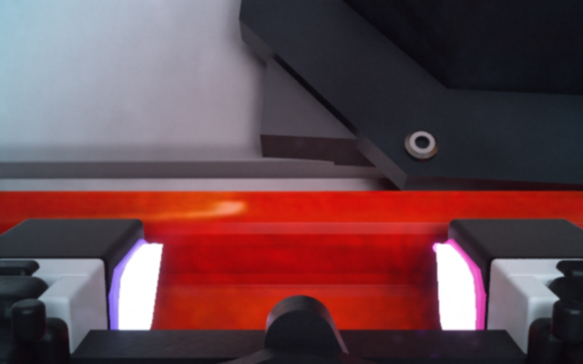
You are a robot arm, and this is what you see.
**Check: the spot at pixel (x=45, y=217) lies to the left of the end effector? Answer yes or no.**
Yes

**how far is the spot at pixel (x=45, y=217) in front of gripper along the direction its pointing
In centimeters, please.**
0.7cm or so.

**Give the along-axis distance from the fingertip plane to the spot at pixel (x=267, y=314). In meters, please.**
0.010m forward.

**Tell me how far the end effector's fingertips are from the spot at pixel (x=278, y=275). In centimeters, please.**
approx 1.5cm

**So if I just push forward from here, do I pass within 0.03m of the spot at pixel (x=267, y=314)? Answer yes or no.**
Yes

